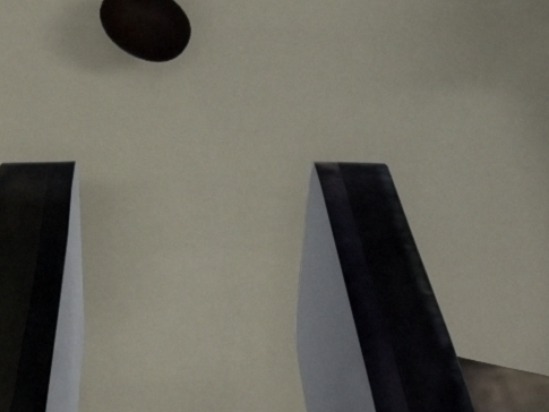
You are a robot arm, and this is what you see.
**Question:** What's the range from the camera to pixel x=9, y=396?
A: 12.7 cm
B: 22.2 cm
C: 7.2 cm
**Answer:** C

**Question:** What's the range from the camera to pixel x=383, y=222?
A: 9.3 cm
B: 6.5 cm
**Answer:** A

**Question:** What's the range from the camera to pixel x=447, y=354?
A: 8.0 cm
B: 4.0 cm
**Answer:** A

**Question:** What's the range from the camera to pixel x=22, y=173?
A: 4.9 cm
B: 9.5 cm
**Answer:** B

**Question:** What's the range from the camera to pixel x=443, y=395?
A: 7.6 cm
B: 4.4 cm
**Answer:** A

